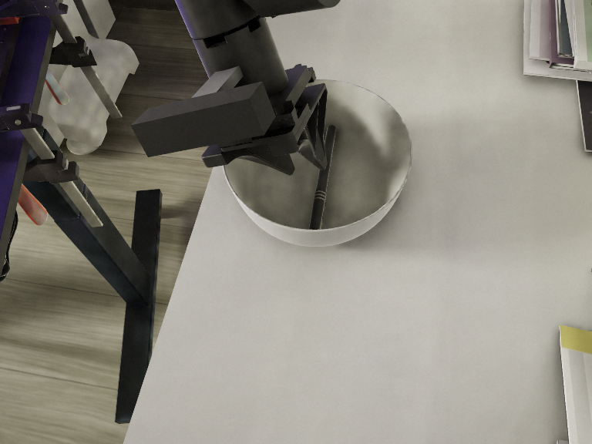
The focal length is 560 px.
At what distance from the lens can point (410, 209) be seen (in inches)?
21.14

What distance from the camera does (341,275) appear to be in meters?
0.51

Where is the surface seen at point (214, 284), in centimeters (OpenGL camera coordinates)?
(-7.5, -5.7, -51.0)

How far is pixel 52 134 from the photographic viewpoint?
5.228 ft

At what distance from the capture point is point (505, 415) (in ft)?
1.43

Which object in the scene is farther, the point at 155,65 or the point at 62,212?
the point at 155,65

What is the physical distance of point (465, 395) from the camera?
44.5 centimetres

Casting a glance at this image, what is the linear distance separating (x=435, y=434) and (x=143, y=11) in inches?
77.91

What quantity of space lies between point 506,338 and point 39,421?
47.41 inches

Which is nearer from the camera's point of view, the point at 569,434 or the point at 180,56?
the point at 569,434

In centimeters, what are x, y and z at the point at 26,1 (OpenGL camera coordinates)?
(-36.0, 29.4, -74.3)

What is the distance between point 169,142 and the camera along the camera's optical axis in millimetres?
368

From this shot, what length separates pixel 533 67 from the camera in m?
0.60

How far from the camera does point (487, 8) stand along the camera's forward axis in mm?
674

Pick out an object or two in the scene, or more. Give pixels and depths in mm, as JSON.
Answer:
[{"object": "purple magazine", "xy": [560, 63], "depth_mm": 582}, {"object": "dark grey rod", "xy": [328, 138], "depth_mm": 556}, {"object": "thin magazine", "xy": [568, 11], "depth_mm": 606}]

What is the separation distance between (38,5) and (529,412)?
2.483ft

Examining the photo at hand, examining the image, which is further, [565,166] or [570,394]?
[565,166]

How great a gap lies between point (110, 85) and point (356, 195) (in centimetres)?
136.8
